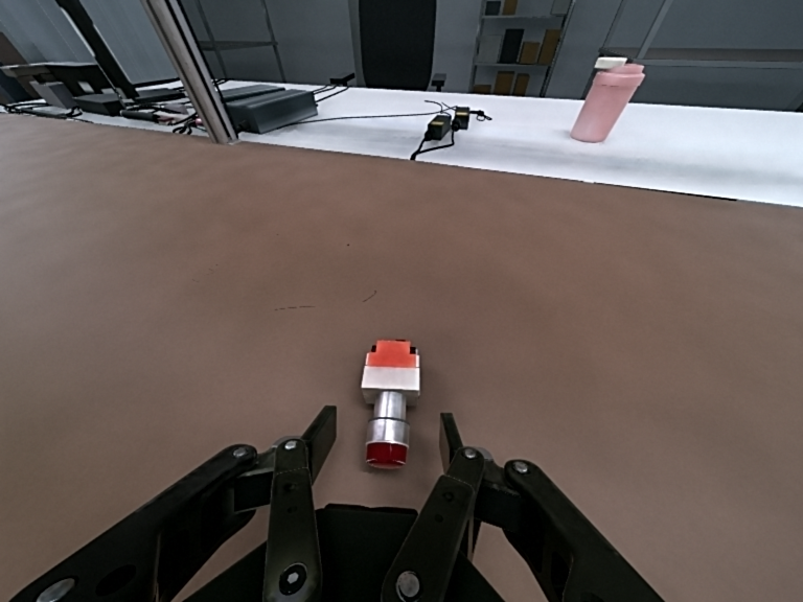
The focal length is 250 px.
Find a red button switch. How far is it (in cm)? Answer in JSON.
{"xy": [400, 365], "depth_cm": 17.3}
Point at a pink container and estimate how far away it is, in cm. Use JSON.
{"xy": [595, 111], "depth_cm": 54.3}
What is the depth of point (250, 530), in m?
0.14
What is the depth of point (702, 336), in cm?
22.4
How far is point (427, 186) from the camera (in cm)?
42.8
